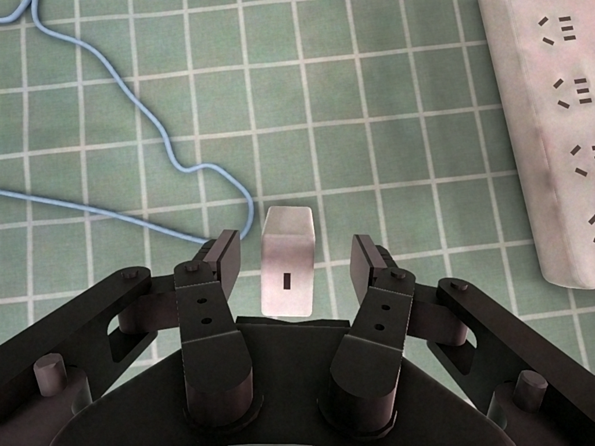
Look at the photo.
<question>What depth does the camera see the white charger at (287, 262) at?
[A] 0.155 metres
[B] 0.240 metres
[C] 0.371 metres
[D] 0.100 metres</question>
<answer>[A]</answer>
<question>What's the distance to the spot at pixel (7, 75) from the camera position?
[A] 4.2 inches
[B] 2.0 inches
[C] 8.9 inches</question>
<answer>[C]</answer>
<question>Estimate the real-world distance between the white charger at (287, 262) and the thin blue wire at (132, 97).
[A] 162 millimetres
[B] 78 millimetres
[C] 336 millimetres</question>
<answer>[A]</answer>
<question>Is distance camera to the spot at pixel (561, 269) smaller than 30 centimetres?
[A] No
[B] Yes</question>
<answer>[B]</answer>
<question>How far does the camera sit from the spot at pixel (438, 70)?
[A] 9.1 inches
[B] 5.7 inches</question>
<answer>[A]</answer>
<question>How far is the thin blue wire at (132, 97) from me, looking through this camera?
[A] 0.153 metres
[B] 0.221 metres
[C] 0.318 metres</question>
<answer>[B]</answer>
